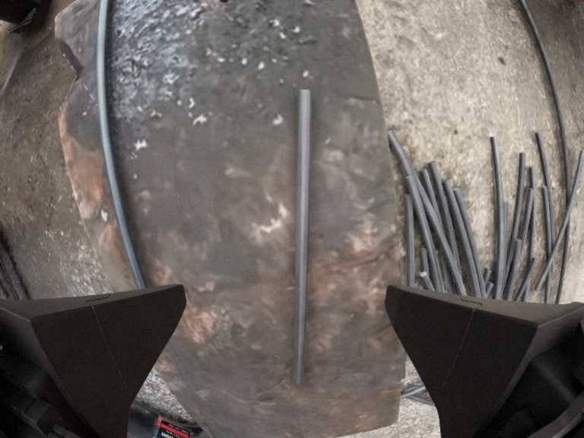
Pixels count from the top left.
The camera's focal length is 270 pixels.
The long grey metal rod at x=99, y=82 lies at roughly 93 mm from the camera.
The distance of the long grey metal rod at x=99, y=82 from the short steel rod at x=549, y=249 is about 372 mm.
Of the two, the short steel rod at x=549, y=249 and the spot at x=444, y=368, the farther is the short steel rod at x=549, y=249.
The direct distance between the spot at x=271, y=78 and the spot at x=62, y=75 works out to 223 mm.
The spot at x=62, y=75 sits 157 mm from the camera.
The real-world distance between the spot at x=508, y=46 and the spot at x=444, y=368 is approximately 253 mm.
